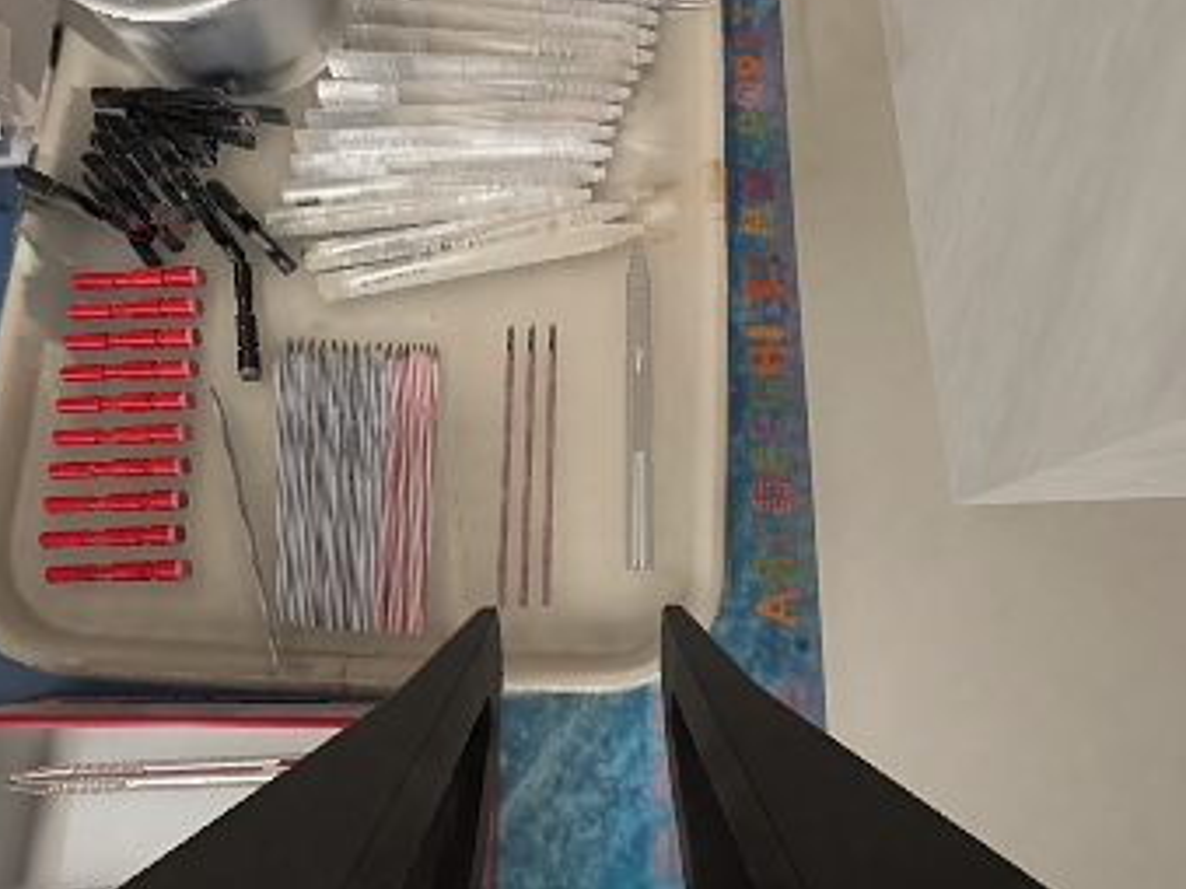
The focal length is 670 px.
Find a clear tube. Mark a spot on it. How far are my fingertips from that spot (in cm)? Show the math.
Where the fingertips would meet: pixel (580, 636), depth ≈ 11.6 cm
Clear tube: pixel (634, 327), depth ≈ 24.9 cm
Ahead = object depth − fingertip depth = 24.9 − 11.6 = 13.3 cm
Right of the fingertips ≈ 1.7 cm
Down from the fingertips ≈ -8.8 cm
Distance = √(ahead² + right² + down²) = √(13.3² + 1.7² + (-8.8)²) = 16.0 cm
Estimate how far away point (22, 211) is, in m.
0.251
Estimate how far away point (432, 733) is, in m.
0.070
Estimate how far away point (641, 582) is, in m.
0.239
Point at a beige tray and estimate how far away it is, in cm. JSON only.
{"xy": [110, 635], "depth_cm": 22.6}
